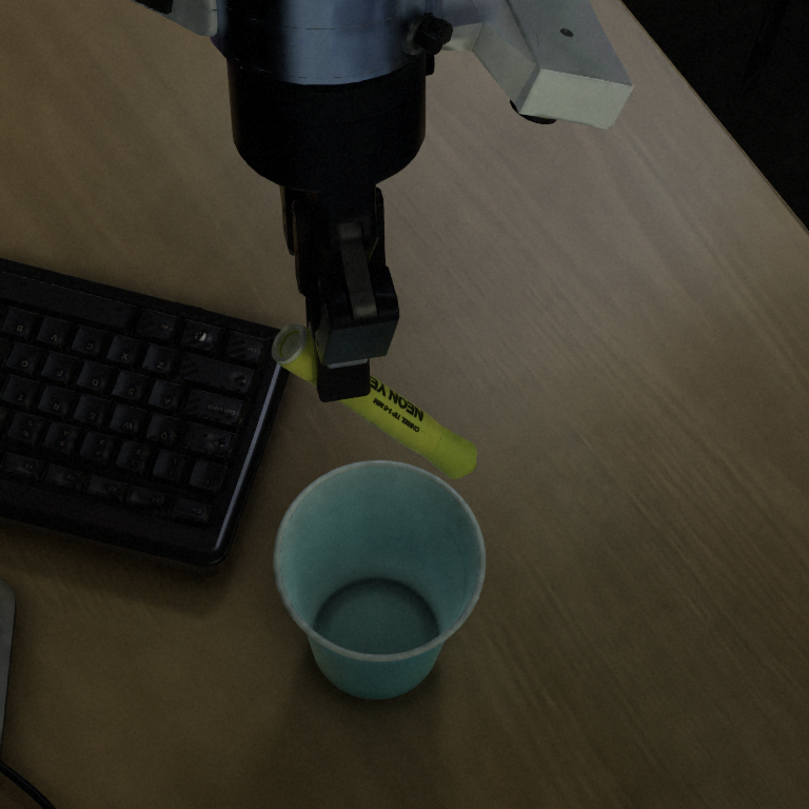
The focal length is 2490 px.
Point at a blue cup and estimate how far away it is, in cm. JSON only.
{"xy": [358, 592], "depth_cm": 124.2}
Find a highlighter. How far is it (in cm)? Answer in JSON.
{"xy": [393, 413], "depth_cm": 105.5}
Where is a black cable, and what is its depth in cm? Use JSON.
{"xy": [35, 796], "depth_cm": 117.7}
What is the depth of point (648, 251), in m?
1.323
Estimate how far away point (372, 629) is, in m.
1.233
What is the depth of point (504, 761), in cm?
121.2
